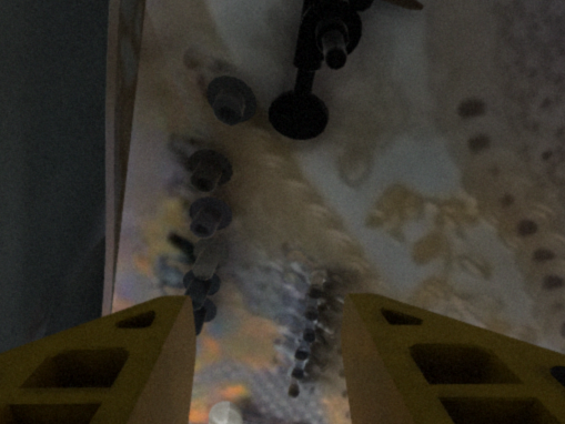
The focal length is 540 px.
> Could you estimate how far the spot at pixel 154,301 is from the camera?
Seen from the camera, the spot at pixel 154,301 lies at a depth of 8.9 centimeters.
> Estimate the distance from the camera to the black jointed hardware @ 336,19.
Measured from the camera, the black jointed hardware @ 336,19 is 15.1 centimeters away.
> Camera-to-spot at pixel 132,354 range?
The z-distance from the camera to the spot at pixel 132,354 is 7.1 centimeters.
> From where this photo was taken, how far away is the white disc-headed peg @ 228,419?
The white disc-headed peg @ 228,419 is at a depth of 23.5 centimeters.
